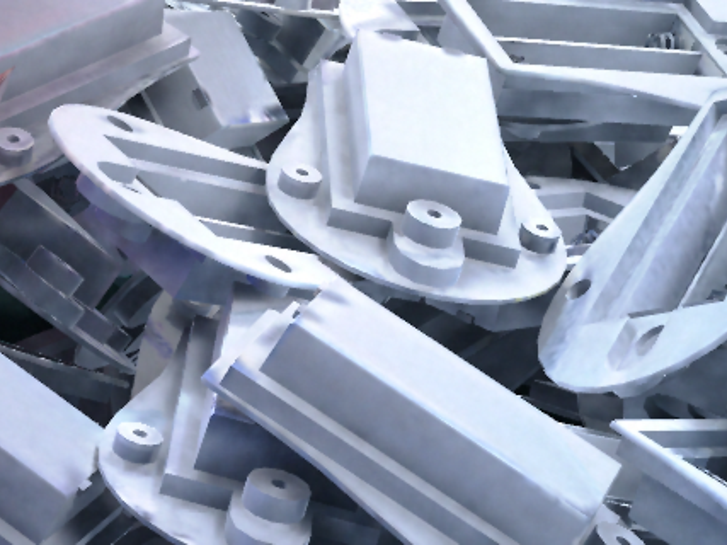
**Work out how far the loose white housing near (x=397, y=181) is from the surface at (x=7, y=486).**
About 10.7 cm

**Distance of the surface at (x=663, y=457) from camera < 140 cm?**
Yes

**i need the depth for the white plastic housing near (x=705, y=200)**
About 62.8 cm

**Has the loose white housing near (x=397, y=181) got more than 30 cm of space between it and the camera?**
Yes

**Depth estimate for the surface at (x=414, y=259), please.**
About 59.6 cm

